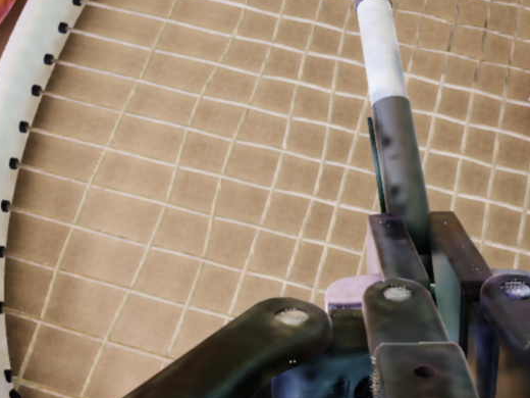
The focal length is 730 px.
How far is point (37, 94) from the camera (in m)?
0.225
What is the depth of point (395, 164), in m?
0.168
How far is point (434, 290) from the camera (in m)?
0.157
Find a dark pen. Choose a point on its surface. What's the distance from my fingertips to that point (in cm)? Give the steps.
Where the fingertips would meet: at (408, 249), depth ≈ 17.1 cm
Dark pen: at (399, 146), depth ≈ 17.0 cm
Ahead = object depth - fingertip depth = 17.0 - 17.1 = -0.1 cm
Right of the fingertips ≈ -0.2 cm
Down from the fingertips ≈ -2.4 cm
Total distance = sqrt(ahead^2 + right^2 + down^2) = sqrt((-0.1)^2 + (-0.2)^2 + (-2.4)^2) = 2.4 cm
